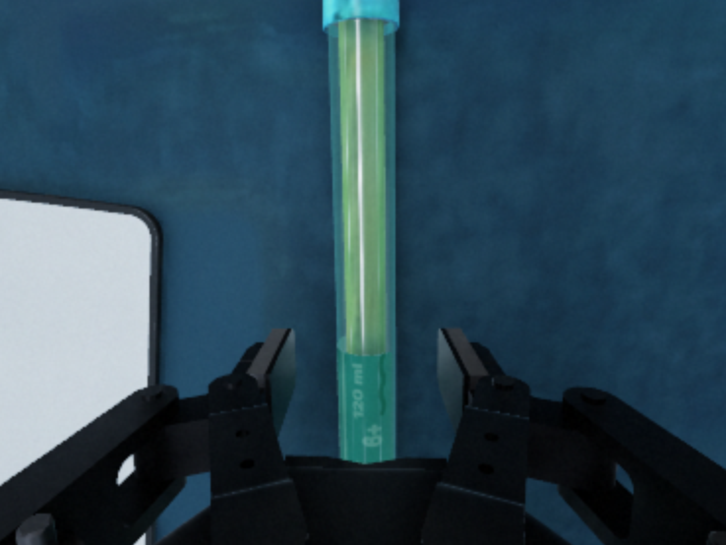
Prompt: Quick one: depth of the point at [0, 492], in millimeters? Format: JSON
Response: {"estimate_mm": 76}

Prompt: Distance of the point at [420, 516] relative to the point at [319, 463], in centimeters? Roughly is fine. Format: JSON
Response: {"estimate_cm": 2}

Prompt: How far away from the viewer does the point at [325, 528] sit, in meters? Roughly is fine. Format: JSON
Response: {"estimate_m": 0.07}

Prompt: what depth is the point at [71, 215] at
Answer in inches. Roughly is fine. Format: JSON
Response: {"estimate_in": 8}

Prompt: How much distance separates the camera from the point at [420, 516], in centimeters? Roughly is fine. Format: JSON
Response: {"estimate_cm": 7}

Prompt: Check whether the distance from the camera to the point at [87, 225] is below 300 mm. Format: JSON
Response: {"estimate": true}

